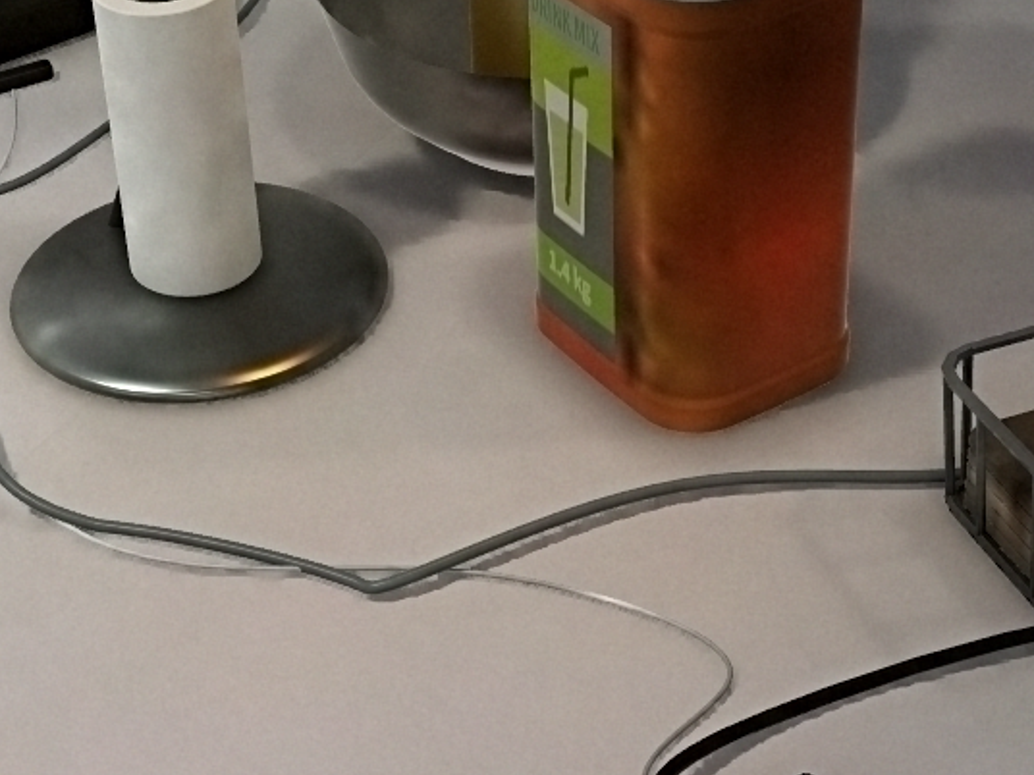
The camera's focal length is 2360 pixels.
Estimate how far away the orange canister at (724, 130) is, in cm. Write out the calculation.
Actual size: about 13.9 cm
Opposite edges: (532, 130), (856, 130)
Size in the image = 856 - 532 = 324 px
Depth = focal length * actual size / size in the image = 2360 * 13.9 / 324 = 101.2 cm
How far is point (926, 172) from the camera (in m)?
1.19
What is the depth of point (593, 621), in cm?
92.5
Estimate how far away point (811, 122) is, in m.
0.96
